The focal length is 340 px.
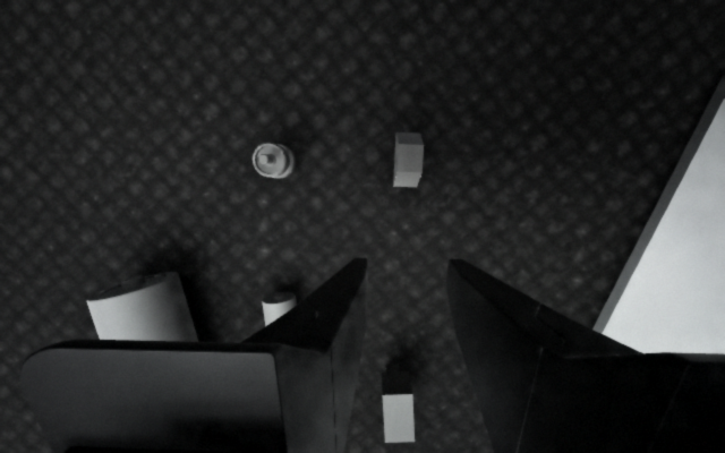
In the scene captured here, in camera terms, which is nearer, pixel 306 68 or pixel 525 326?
pixel 525 326

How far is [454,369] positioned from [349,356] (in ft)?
0.348

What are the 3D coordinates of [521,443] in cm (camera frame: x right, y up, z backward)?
(3.0, -4.0, -6.4)

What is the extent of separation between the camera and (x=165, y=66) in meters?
0.146

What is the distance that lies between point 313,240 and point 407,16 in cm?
10.2

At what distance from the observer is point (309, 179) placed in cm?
15.1

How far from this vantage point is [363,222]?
153 mm

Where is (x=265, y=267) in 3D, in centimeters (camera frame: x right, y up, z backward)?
(-4.5, -1.9, -15.8)

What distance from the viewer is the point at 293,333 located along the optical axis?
0.199 ft

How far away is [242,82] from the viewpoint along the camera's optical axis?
0.146m

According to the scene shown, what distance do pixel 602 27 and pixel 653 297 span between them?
0.115 metres

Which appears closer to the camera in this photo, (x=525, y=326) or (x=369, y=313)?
(x=525, y=326)

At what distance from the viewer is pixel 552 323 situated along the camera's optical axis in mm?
64

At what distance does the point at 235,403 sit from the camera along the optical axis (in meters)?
0.037

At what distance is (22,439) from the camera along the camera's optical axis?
0.175m

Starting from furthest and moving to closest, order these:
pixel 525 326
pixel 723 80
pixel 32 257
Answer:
pixel 32 257 → pixel 723 80 → pixel 525 326

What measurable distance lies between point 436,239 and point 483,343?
0.078 meters
